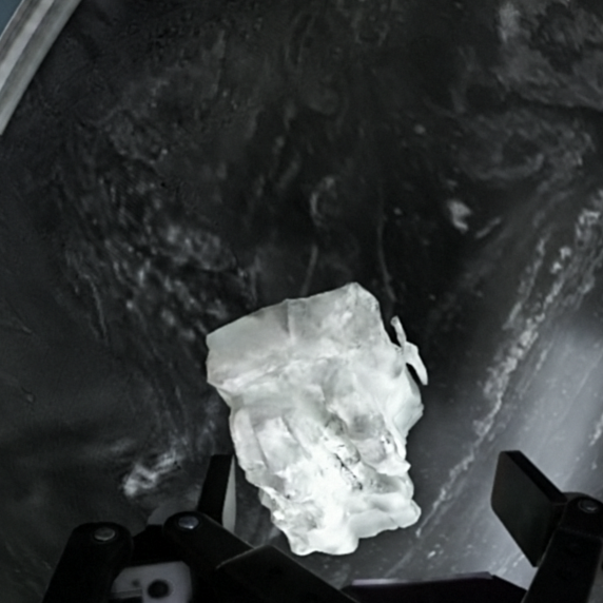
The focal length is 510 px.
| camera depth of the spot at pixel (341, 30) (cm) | 17.2 |
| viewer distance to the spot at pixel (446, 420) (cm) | 19.2 |
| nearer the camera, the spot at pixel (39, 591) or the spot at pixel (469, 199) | spot at pixel (469, 199) |
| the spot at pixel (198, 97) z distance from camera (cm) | 18.0 |
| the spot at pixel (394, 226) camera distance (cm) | 18.2 |
